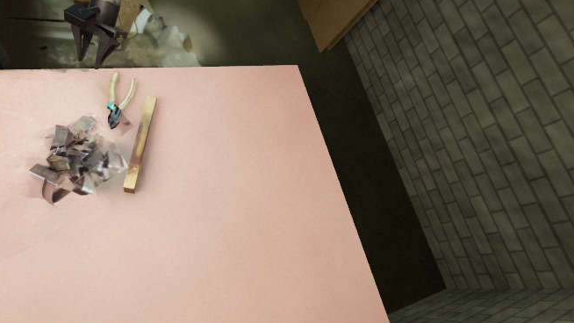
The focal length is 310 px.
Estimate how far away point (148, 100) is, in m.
0.78
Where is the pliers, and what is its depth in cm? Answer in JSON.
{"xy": [113, 123], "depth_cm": 76.5}
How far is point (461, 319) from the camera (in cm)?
157.4
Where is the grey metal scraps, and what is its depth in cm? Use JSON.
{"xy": [81, 152], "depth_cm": 70.3}
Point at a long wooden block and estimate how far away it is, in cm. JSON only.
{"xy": [146, 125], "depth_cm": 76.0}
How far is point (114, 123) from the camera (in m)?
0.77
